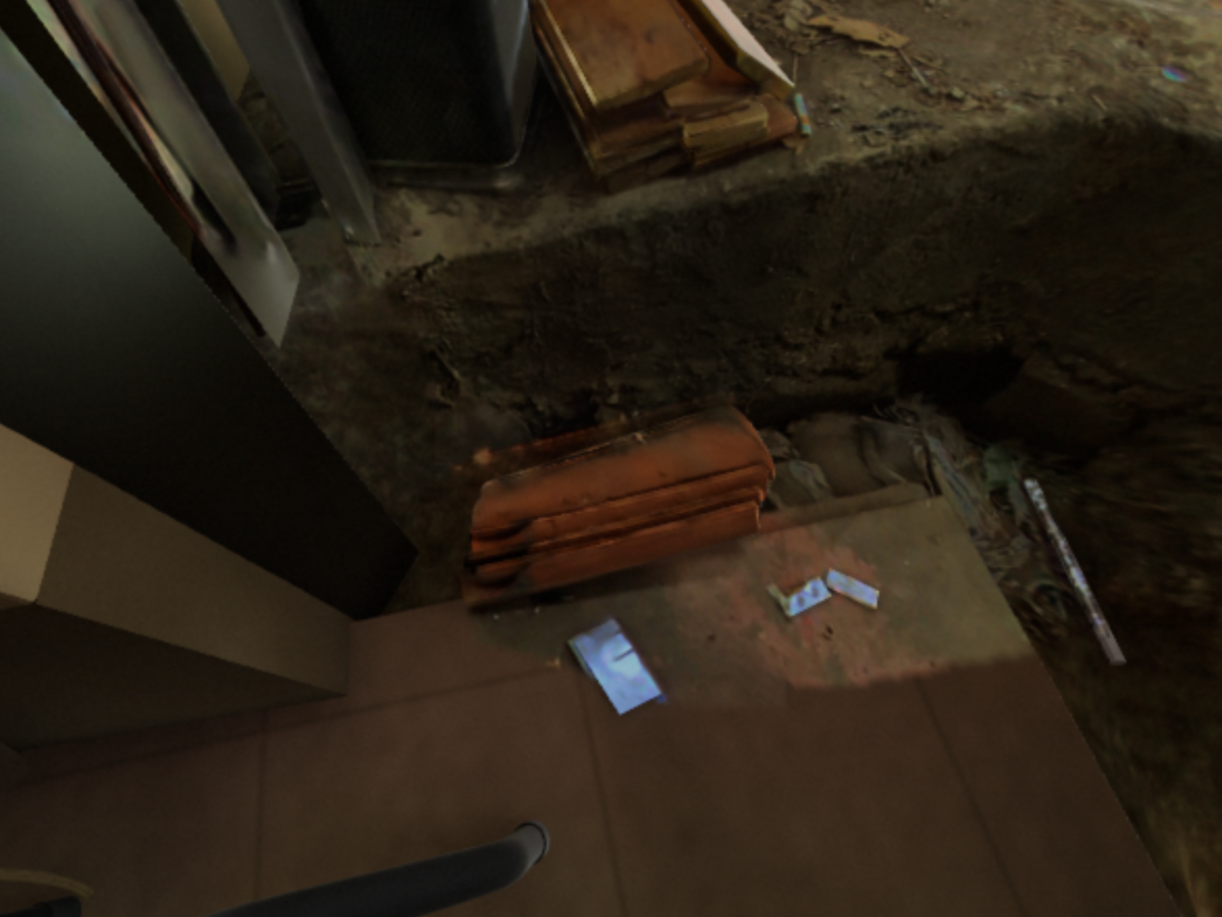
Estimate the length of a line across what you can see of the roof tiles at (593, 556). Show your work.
Physical size ≈ 28.5 cm
Opposite edges: (459, 589), (758, 517)
Size in the image = √((758 - 459)² + (589 - 517)²) = 308 px
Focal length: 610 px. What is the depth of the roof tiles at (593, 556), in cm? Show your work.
Depth = focal length × physical size / size in the image = 610 × 28.5 / 308 = 56.4 cm
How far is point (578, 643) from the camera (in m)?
0.59
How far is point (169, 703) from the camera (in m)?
0.49
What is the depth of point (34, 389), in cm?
27.3
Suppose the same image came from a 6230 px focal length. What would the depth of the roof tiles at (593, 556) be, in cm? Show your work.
Depth = focal length × physical size / size in the image = 6230 × 28.5 / 308 = 576.5 cm
